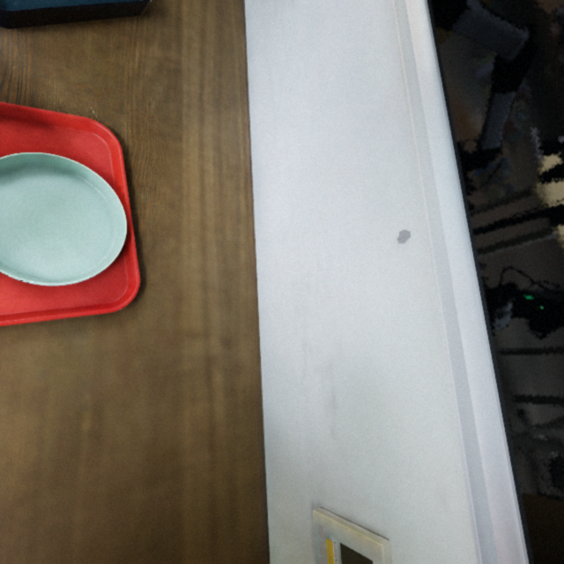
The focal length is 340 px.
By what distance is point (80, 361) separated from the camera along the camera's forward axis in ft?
1.557

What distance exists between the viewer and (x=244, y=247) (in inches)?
26.29

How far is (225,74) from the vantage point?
0.725 meters

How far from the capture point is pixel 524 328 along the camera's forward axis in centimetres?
33.2

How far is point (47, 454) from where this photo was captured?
43.4 cm

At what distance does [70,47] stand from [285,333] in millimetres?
577

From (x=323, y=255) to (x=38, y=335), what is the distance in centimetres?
40.4

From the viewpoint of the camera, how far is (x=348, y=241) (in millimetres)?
478

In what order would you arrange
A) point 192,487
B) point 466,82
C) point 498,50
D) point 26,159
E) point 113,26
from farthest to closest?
point 113,26 → point 192,487 → point 26,159 → point 466,82 → point 498,50

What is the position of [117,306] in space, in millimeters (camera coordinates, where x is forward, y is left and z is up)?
(499, 238, -35)

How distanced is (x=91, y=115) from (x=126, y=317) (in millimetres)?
328

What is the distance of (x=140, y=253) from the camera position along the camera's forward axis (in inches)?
21.67

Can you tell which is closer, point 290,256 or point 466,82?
point 466,82

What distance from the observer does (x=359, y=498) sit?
43.2cm

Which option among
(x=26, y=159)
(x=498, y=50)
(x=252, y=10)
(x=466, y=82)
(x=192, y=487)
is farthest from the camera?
(x=252, y=10)

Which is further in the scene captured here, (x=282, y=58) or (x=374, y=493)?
(x=282, y=58)

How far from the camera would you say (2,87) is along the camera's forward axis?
485 millimetres

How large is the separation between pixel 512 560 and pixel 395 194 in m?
0.386

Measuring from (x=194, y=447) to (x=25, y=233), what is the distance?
390mm

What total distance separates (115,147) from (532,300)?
59.3 cm

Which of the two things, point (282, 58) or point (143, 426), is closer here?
point (143, 426)

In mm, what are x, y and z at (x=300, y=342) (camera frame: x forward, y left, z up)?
(549, -29, -96)

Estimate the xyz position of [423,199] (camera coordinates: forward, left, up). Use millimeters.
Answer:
(388, -159, 93)
